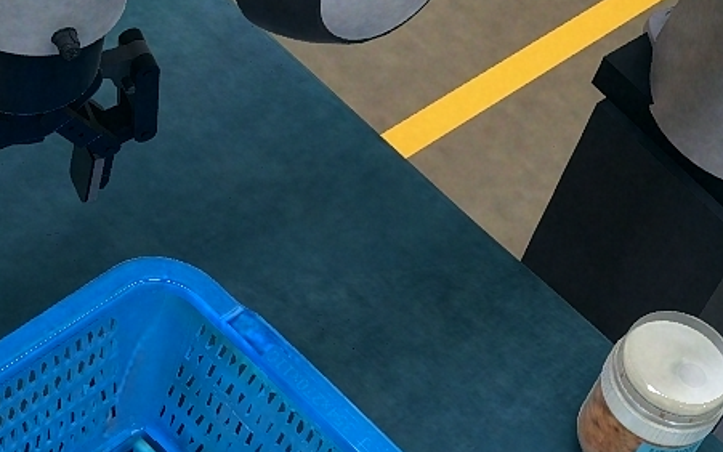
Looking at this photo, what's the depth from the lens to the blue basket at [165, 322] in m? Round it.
1.0 metres, roughly.
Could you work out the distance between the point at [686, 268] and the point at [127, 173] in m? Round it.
Around 0.4 metres.
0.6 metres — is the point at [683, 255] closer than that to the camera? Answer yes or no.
no
